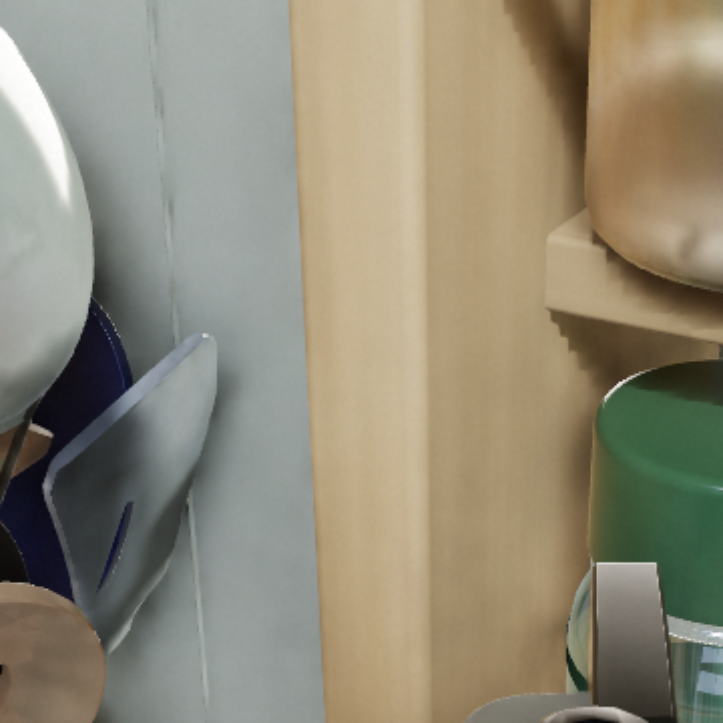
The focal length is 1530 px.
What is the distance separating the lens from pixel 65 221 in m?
0.252

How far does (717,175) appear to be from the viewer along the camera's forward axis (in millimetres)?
152

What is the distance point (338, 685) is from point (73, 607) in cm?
6.1

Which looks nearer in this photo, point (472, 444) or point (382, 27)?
point (382, 27)

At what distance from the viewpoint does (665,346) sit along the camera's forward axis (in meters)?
0.221

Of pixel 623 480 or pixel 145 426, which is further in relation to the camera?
pixel 145 426

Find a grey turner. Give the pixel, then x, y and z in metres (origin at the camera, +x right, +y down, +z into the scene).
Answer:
[129, 442], at (-0.042, 0.015, 0.284)

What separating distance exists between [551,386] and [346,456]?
0.033m

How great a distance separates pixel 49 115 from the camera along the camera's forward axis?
0.260 metres

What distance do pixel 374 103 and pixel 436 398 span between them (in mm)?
32

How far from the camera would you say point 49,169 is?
0.821 ft

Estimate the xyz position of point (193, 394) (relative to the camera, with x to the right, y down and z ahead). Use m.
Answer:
(-0.032, 0.006, 0.294)

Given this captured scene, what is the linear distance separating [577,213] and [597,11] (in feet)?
0.094

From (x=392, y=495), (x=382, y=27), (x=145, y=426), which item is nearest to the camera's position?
(x=382, y=27)

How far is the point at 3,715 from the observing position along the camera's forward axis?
25.0 centimetres

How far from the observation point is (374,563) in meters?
0.169

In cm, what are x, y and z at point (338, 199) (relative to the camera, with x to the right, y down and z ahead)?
(-0.2, -1.6, 15.3)

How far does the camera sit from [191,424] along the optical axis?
30.2cm
